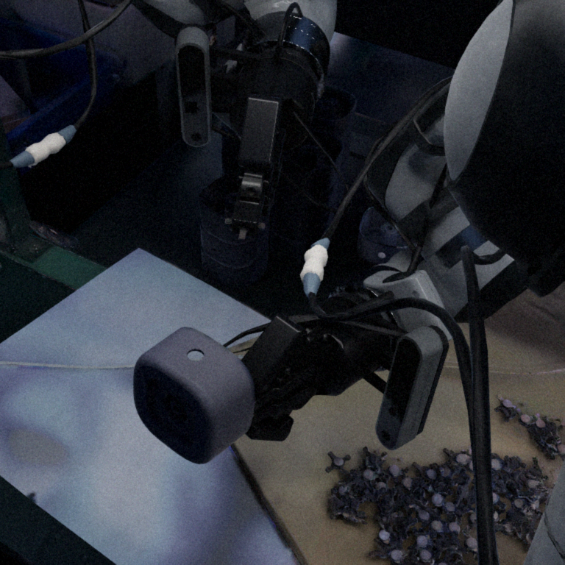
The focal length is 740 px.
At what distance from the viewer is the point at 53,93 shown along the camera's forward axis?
54.98 inches

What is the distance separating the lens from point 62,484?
785 millimetres

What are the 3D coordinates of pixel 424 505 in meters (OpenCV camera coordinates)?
(0.147, 0.231, 0.767)

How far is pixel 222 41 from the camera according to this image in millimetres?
1668

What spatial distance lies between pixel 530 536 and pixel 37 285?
26.37 inches

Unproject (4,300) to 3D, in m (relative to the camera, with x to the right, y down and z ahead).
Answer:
(-0.360, 0.023, 0.960)

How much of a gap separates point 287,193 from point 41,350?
0.36 meters

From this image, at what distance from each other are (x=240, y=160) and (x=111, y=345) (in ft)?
1.32

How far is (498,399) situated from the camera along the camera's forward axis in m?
0.89

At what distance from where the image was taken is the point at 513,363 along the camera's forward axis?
0.93 m

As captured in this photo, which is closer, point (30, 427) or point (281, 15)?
point (281, 15)

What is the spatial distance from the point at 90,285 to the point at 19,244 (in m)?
0.13

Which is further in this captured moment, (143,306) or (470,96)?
(143,306)

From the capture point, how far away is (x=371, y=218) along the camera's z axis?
1.08 m

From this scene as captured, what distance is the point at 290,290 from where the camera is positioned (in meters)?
1.01

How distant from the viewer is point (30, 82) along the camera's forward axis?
1407 mm

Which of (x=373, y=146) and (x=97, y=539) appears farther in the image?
(x=97, y=539)
